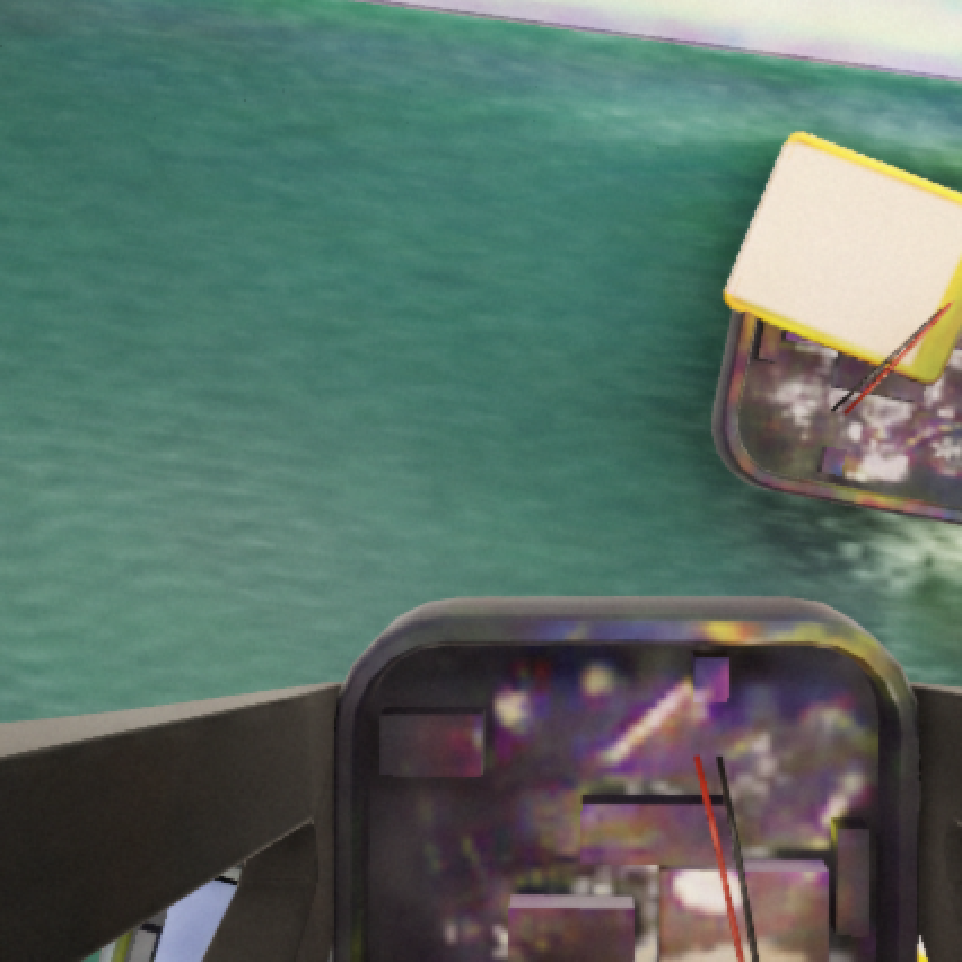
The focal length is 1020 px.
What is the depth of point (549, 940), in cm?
8.8
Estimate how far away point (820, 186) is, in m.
0.143
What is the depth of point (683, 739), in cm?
9.0
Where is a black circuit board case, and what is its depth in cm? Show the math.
Pixel: (861, 305)
Opposite edges: (869, 510), (931, 183)
Span in pixels = sqrt((931 - 869)^2 + (510 - 183)^2) = 333 px
Physical span ≈ 4.7 cm
Depth = focal length * physical span / span in pixels = 1020 * 4.7 / 333 = 14.4 cm
